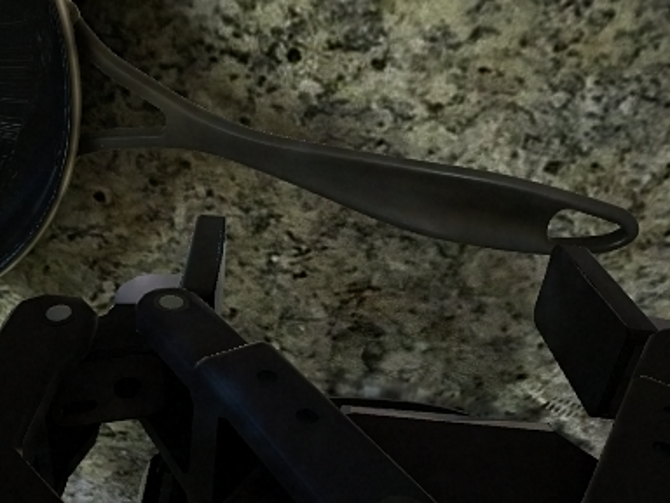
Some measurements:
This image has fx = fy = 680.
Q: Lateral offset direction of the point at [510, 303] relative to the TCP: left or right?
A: right
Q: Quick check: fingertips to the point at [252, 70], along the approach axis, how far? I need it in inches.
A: 5.9 inches
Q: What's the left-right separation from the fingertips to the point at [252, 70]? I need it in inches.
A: left by 1.5 inches
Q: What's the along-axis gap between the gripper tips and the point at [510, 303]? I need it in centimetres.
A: 16.1 centimetres
